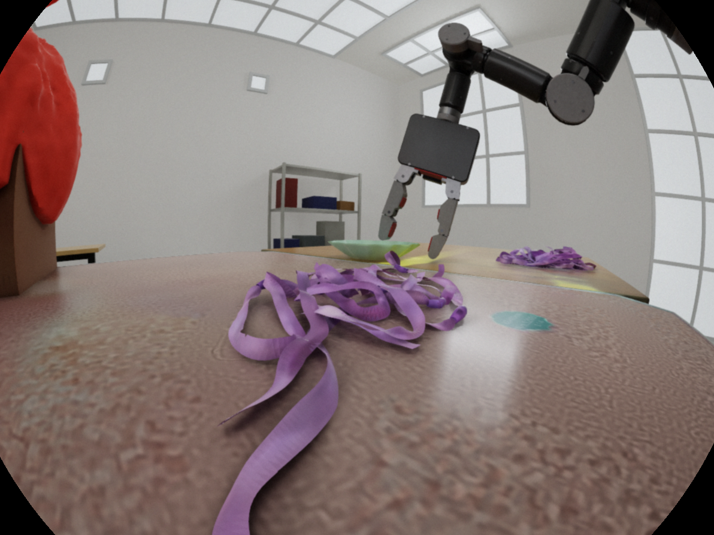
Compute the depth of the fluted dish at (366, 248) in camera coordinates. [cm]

49.5 centimetres

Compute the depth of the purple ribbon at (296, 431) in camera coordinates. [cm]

6.7 centimetres

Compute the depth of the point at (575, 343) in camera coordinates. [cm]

12.7 centimetres

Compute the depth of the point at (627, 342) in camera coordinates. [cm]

11.4 centimetres

